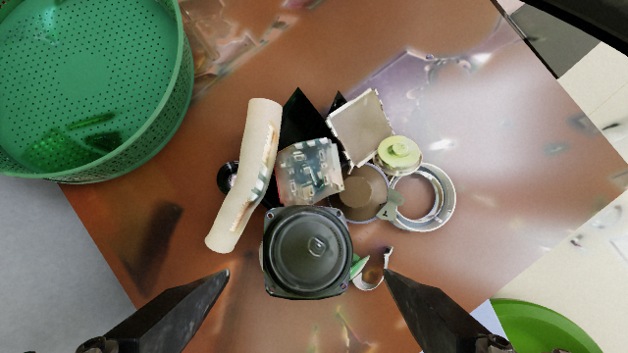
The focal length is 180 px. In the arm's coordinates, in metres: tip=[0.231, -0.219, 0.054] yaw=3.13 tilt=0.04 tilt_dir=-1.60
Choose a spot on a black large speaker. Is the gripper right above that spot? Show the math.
Black large speaker: pixel (290, 247)
Spot straight below the gripper: (308, 245)
Error right in the image ≈ -0.016 m
Error up in the image ≈ -0.002 m
Image right, in the arm's axes = (cos(yaw), sin(yaw)) = (cos(3.13), sin(3.13)) = (-1.000, 0.012)
Image up, in the arm's axes = (-sin(yaw), cos(yaw)) = (-0.012, -1.000)
Move = error right × image right + error up × image up = -0.016 × (-1.000, 0.012) + (-0.002) × (-0.012, -1.000) = (0.016, 0.002) m
Goal = tip + move = (0.231, -0.219) + (0.016, 0.002) = (0.247, -0.217) m
Length of the move = √(0.016² + 0.002²) = 0.016 m
Lined up (within 0.02 m)? 0.016 < 0.02, so yes
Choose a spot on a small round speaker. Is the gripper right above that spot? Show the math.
Small round speaker: pixel (359, 199)
Spot straight below the gripper: (308, 245)
Error right in the image ≈ 0.050 m
Error up in the image ≈ 0.041 m
Image right, in the arm's axes = (cos(yaw), sin(yaw)) = (cos(3.13), sin(3.13)) = (-1.000, 0.012)
Image up, in the arm's axes = (-sin(yaw), cos(yaw)) = (-0.012, -1.000)
Move = error right × image right + error up × image up = 0.050 × (-1.000, 0.012) + 0.041 × (-0.012, -1.000) = (-0.050, -0.040) m
Goal = tip + move = (0.231, -0.219) + (-0.050, -0.040) = (0.181, -0.259) m
Length of the move = √((-0.050)² + (-0.040)²) = 0.064 m
Lined up (within 0.02 m)? 0.064 ≥ 0.02, so no
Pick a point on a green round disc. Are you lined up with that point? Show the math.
Green round disc: pixel (399, 156)
Spot straight below the gripper: (308, 245)
Error right in the image ≈ 0.099 m
Error up in the image ≈ 0.086 m
Image right, in the arm's axes = (cos(yaw), sin(yaw)) = (cos(3.13), sin(3.13)) = (-1.000, 0.012)
Image up, in the arm's axes = (-sin(yaw), cos(yaw)) = (-0.012, -1.000)
Move = error right × image right + error up × image up = 0.099 × (-1.000, 0.012) + 0.086 × (-0.012, -1.000) = (-0.100, -0.085) m
Goal = tip + move = (0.231, -0.219) + (-0.100, -0.085) = (0.131, -0.304) m
Length of the move = √((-0.100)² + (-0.085)²) = 0.131 m
Lined up (within 0.02 m)? 0.131 ≥ 0.02, so no
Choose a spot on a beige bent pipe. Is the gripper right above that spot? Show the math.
Beige bent pipe: pixel (231, 225)
Spot straight below the gripper: (308, 245)
Error right in the image ≈ -0.069 m
Error up in the image ≈ 0.019 m
Image right, in the arm's axes = (cos(yaw), sin(yaw)) = (cos(3.13), sin(3.13)) = (-1.000, 0.012)
Image up, in the arm's axes = (-sin(yaw), cos(yaw)) = (-0.012, -1.000)
Move = error right × image right + error up × image up = -0.069 × (-1.000, 0.012) + 0.019 × (-0.012, -1.000) = (0.069, -0.020) m
Goal = tip + move = (0.231, -0.219) + (0.069, -0.020) = (0.300, -0.239) m
Length of the move = √(0.069² + (-0.020)²) = 0.072 m
Lined up (within 0.02 m)? 0.072 ≥ 0.02, so no
